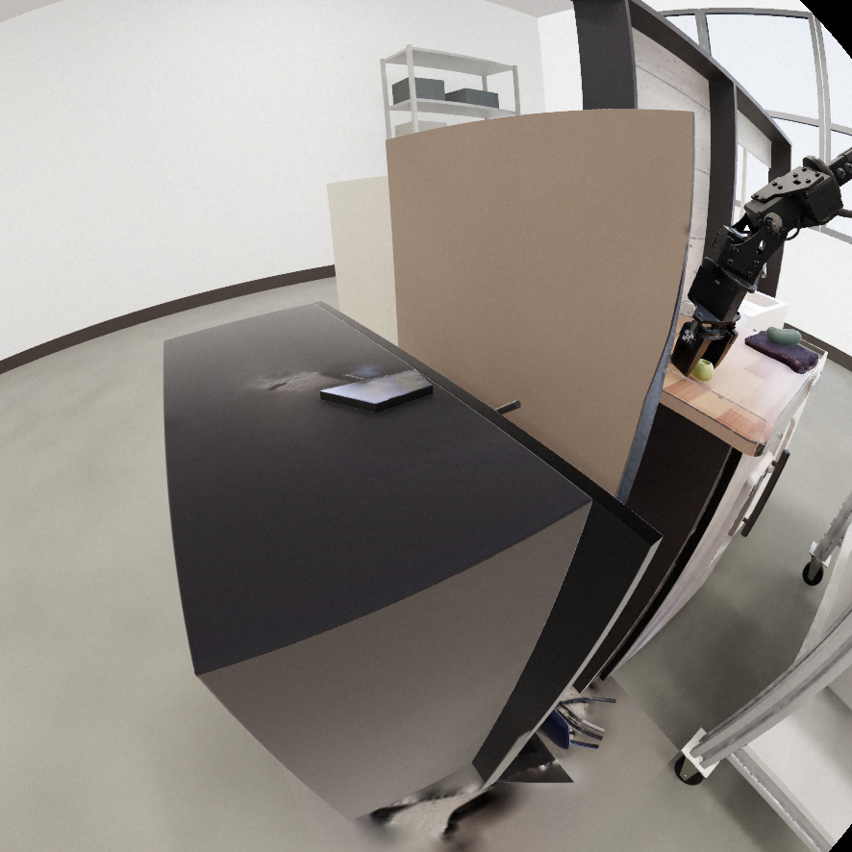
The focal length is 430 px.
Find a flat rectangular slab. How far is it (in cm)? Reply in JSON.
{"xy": [407, 388], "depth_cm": 29.3}
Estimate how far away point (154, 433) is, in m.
1.374
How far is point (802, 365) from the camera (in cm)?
32.9
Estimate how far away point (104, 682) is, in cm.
61.6
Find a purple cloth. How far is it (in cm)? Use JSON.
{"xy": [799, 363], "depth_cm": 32.8}
